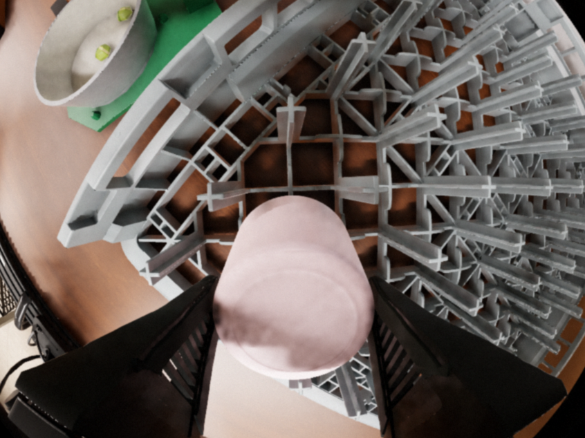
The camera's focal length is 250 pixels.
Input: Distance of the pink cup @ 276,258 from the lens?
Output: 7.4 centimetres.
Input: What is the distance between the camera and the spot at pixel 402,72?
Output: 18.9 centimetres.
Input: Which one is deeper in the image, the mortar @ 75,70 or the gray dishwasher rack @ 494,16?
Output: The mortar.
Input: Compared with the spot at pixel 476,238, is the spot at pixel 376,263 farther from the camera? (yes/no)
Output: Yes.
Input: Camera-to-spot at pixel 369,195 range?
Output: 11.5 centimetres.
